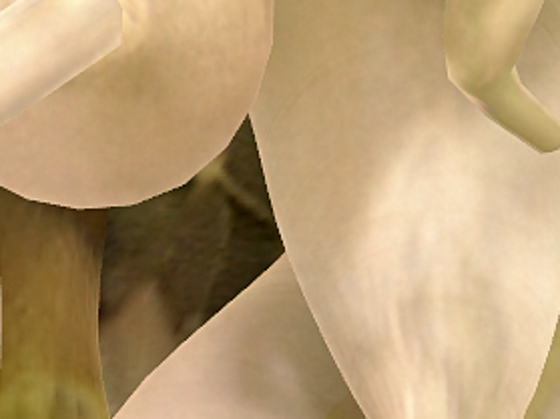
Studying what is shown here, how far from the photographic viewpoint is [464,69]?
0.322 feet

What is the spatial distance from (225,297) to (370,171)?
10.0 centimetres

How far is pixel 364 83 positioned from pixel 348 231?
21 mm

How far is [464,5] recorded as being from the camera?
94mm

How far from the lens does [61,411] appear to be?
229 mm

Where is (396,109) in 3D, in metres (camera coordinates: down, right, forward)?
(-0.012, 0.014, 0.162)

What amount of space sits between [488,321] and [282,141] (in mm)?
41

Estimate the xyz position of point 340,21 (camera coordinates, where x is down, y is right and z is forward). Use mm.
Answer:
(-24, 8, 174)

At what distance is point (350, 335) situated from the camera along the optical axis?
0.153 metres

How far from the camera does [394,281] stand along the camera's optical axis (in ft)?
0.495

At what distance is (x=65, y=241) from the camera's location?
24.1 cm

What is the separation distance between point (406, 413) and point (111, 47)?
61 millimetres

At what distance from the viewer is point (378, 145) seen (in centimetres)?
16.0

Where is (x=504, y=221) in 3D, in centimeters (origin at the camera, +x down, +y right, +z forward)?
(0.1, 2.6, 15.6)

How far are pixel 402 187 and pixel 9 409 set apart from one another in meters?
0.097

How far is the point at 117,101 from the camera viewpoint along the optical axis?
0.113 metres

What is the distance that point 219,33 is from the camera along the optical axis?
0.399 ft
